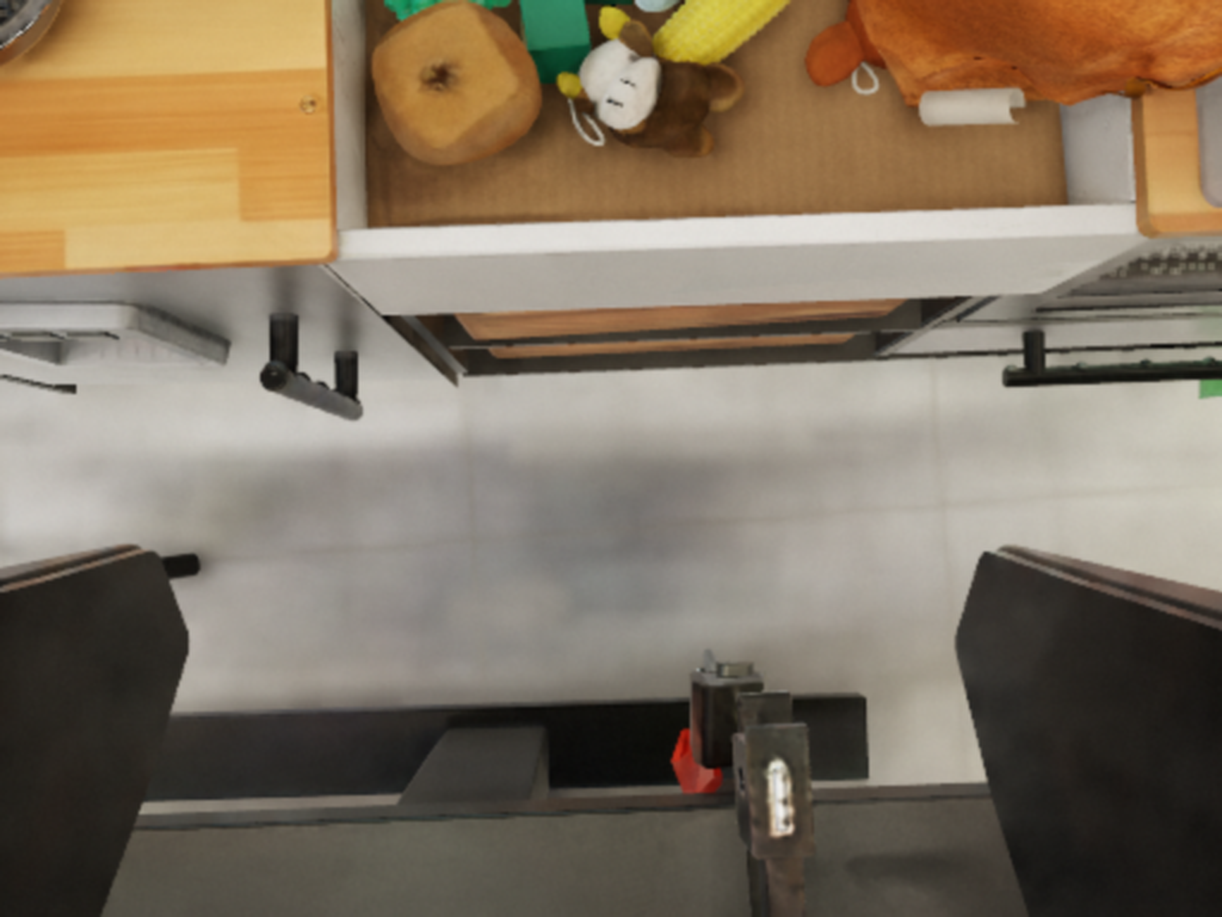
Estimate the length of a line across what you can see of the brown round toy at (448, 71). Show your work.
True size ≈ 6.8 cm
Edges: (419, 12), (490, 154)
Size in the image = √((490 - 419)² + (154 - 12)²) = 159 px
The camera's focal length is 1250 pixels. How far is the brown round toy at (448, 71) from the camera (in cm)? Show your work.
Depth = focal length · true size / size in the image = 1250 · 6.8 / 159 = 53.5 cm
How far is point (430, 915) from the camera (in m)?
0.353
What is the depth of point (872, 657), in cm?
106.0
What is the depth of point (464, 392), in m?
1.070
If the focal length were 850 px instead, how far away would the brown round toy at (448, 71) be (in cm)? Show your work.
Depth = focal length · true size / size in the image = 850 · 6.8 / 159 = 36.4 cm
